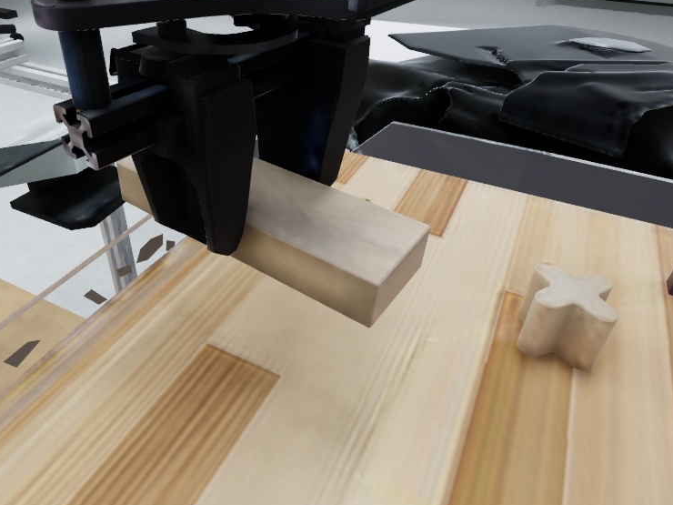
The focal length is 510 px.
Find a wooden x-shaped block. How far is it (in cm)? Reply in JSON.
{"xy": [556, 313], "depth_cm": 17.3}
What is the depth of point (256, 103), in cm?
14.8
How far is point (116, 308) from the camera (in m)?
0.20
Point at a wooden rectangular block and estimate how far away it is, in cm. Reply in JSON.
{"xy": [364, 238], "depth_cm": 12.6}
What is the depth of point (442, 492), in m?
0.14
